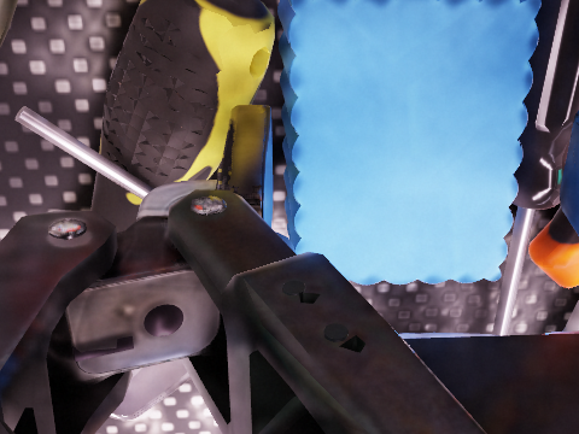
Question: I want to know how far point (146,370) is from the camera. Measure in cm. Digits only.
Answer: 19.8

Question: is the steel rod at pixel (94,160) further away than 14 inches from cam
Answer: No.

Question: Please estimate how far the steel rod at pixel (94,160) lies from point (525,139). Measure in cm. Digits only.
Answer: 8.9

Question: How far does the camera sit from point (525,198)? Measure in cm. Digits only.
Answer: 17.6

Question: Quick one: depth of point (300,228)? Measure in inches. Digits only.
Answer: 6.5

